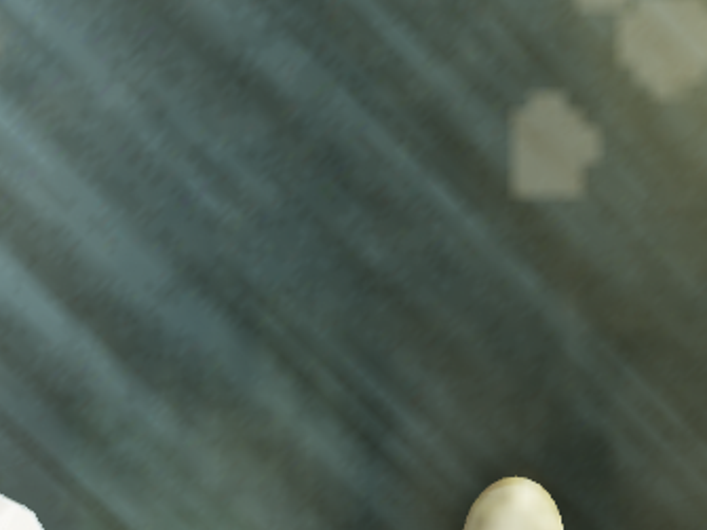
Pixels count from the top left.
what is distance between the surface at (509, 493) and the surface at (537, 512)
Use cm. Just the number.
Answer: 0.4
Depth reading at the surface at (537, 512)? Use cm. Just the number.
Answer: 18.2
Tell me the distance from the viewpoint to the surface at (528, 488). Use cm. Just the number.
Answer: 18.1
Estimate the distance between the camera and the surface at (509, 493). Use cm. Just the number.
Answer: 18.1
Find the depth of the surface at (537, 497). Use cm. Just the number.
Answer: 18.2
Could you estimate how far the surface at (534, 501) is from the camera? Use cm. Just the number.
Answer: 18.2
